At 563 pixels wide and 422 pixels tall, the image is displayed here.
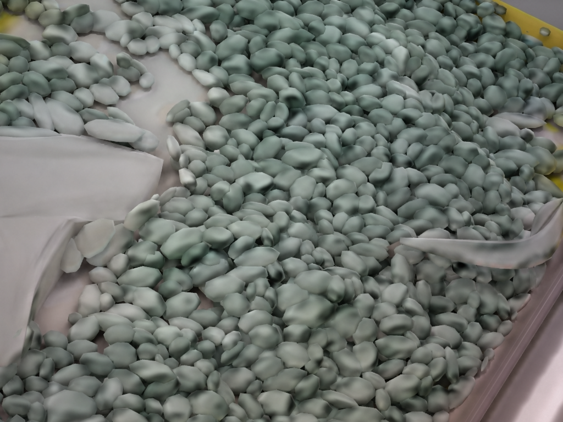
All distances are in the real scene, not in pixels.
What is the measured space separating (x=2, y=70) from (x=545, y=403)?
0.568 feet

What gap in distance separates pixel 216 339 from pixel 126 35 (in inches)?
4.88

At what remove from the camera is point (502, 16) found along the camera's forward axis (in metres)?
0.49

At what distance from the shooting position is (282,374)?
35.7 cm

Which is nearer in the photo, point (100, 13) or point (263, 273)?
point (263, 273)

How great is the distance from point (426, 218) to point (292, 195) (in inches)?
1.41

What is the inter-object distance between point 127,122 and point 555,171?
0.414 ft

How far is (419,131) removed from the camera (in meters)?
0.42

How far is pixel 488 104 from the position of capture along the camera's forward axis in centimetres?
45.7

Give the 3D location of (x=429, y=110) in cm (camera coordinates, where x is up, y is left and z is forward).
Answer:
(2.9, -4.2, 43.2)

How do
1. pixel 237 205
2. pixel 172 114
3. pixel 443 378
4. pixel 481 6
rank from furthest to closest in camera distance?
pixel 481 6
pixel 172 114
pixel 237 205
pixel 443 378

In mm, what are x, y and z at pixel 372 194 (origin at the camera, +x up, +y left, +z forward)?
(4, -24, 403)

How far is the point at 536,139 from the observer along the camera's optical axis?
44.9cm

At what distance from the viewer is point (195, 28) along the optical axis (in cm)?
45.4

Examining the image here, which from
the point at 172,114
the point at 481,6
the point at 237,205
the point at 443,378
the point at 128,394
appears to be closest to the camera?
the point at 128,394

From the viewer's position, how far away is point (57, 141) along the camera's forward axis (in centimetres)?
40.1

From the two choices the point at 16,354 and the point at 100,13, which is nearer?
the point at 16,354

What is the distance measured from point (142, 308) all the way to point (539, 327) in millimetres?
107

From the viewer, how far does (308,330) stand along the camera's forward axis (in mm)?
364

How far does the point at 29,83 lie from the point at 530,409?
0.532ft

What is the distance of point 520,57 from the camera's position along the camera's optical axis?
471 millimetres

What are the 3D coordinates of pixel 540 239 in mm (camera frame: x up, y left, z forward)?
(-8, -68, 397)

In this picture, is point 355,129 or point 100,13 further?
point 100,13
